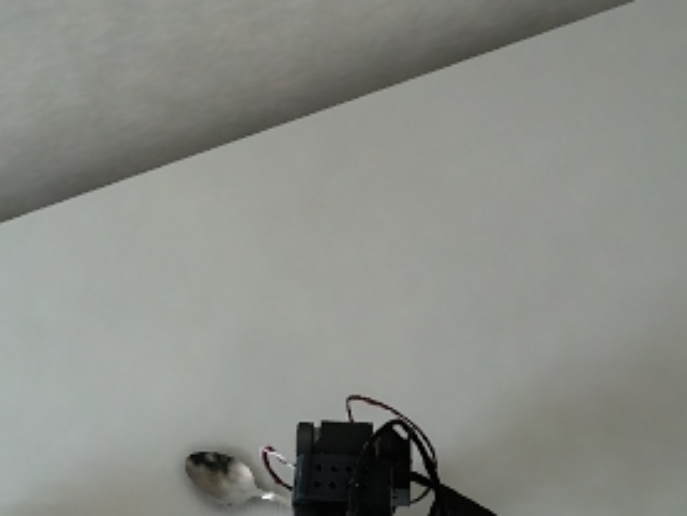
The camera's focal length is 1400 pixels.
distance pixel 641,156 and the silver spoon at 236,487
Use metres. 0.382 m.
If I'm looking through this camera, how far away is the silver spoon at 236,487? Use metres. 0.943 m.
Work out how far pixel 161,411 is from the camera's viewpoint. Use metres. 0.966 m.
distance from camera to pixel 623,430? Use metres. 0.960 m.
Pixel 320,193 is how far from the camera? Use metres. 1.031 m.
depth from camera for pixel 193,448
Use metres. 0.955 m.
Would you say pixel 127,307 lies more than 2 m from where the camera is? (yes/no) No.
